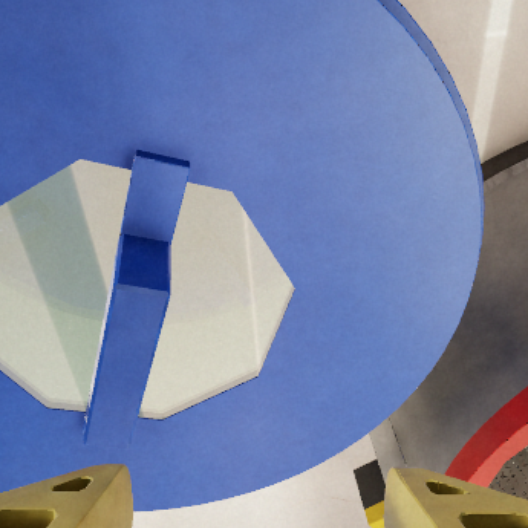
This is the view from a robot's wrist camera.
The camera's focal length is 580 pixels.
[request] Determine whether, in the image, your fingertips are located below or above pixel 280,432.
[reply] below
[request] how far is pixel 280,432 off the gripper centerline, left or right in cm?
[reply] right: 1 centimetre
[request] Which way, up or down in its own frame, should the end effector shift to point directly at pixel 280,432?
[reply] down
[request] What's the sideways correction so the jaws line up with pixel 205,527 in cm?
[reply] left: 4 centimetres
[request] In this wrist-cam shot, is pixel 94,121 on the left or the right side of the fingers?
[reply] left
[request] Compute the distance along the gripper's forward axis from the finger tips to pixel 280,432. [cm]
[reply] 10 centimetres
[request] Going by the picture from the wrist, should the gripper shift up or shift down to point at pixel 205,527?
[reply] down
